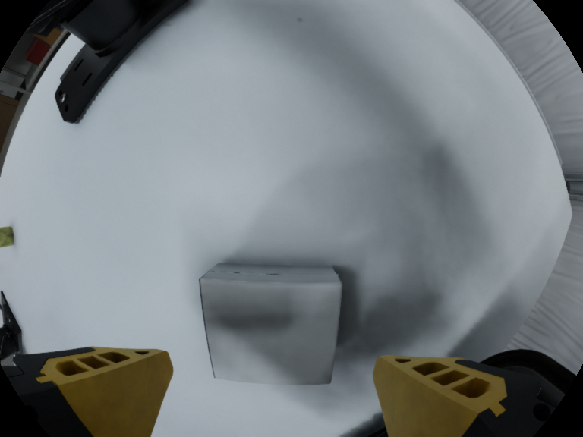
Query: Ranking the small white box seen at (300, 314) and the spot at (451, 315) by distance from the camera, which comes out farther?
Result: the spot at (451, 315)
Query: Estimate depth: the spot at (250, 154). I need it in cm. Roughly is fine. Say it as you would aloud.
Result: fourteen centimetres
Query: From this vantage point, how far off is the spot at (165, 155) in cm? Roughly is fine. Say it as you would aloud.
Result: fourteen centimetres
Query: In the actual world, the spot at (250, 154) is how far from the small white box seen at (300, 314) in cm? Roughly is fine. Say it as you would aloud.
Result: ten centimetres
